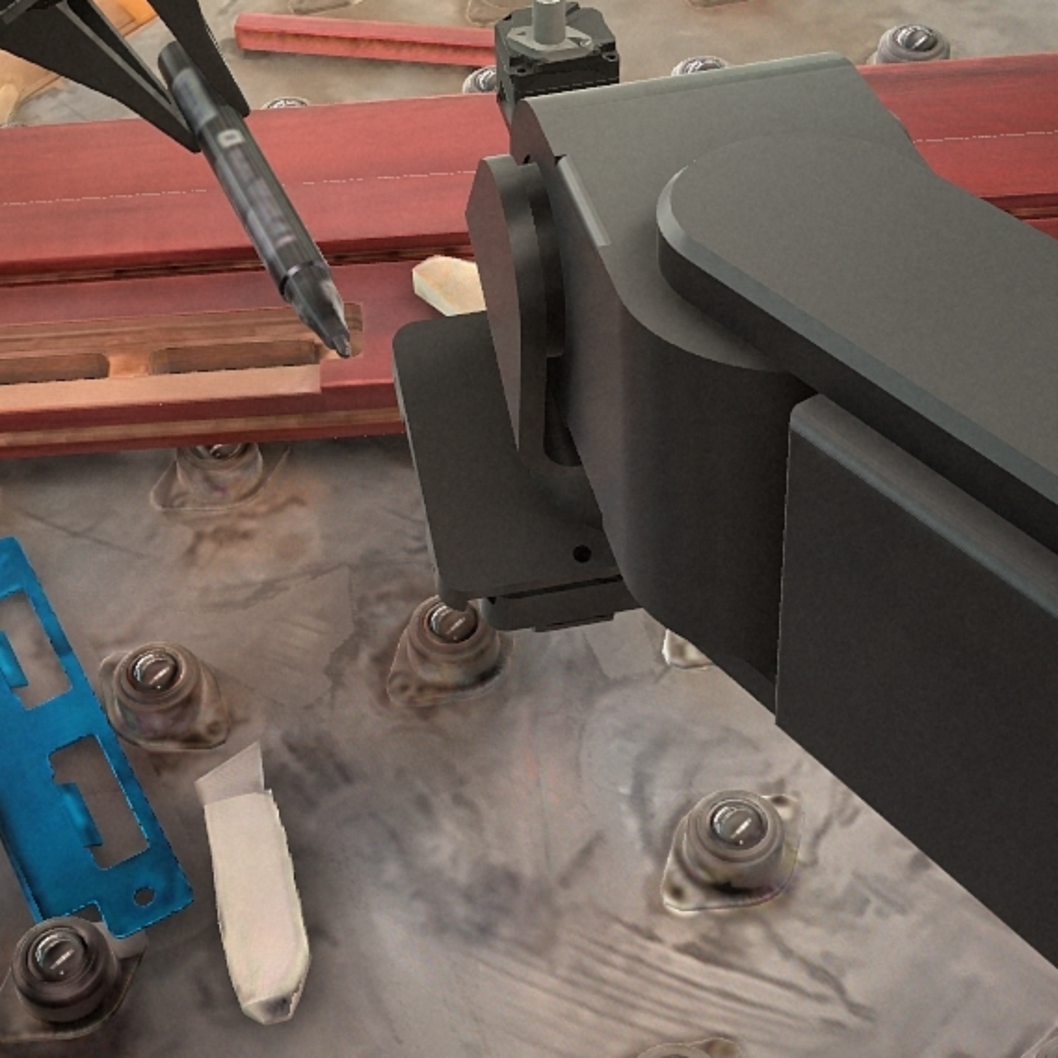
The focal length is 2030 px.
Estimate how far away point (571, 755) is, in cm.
55.3
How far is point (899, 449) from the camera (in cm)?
26.9
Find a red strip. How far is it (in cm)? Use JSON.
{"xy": [426, 43], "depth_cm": 74.5}
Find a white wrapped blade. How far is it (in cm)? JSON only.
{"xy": [266, 971], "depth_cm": 50.9}
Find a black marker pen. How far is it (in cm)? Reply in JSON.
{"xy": [255, 205], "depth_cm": 55.3}
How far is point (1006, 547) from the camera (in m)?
0.252
